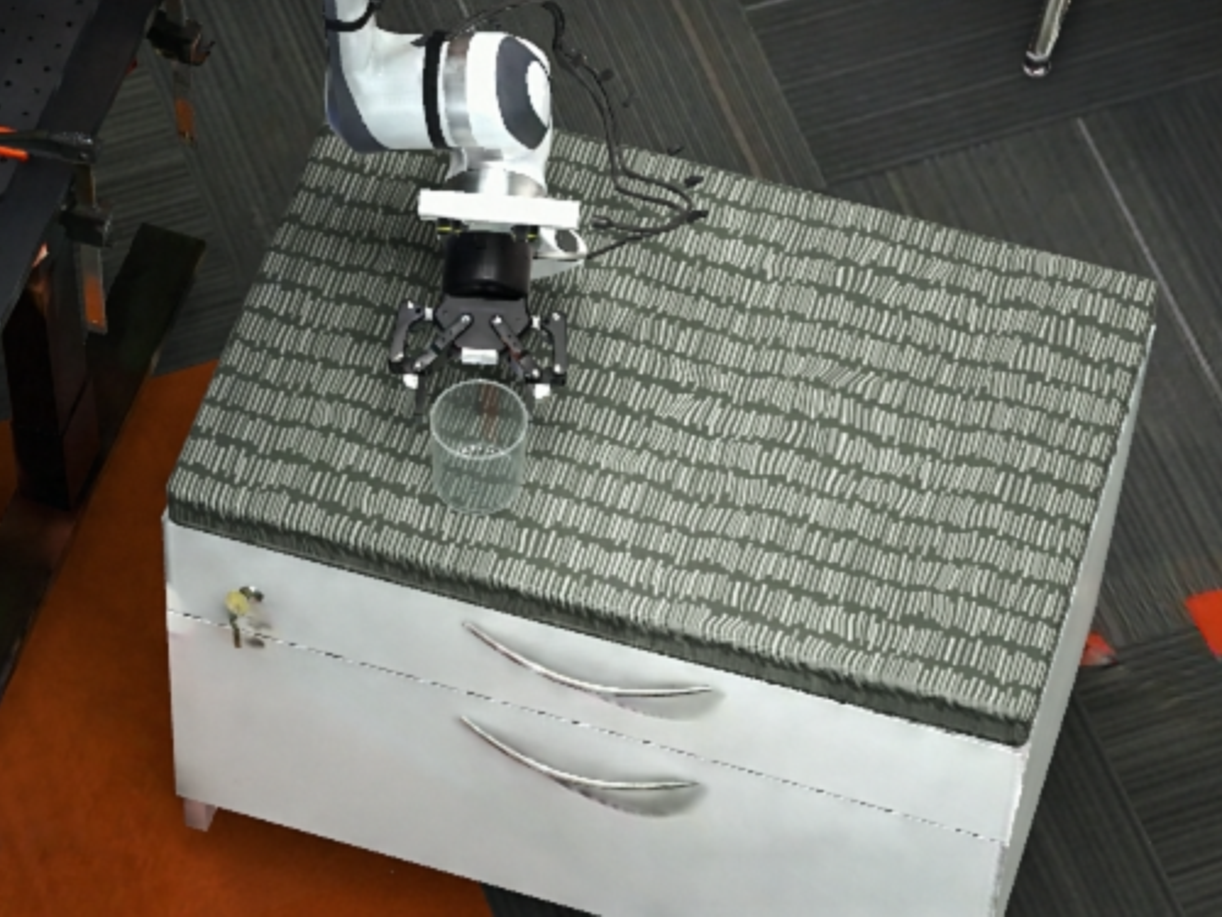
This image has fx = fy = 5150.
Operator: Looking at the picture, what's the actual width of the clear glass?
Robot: ~0.08 m
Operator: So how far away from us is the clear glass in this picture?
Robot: ~4.36 m
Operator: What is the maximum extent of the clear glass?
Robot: ~0.12 m
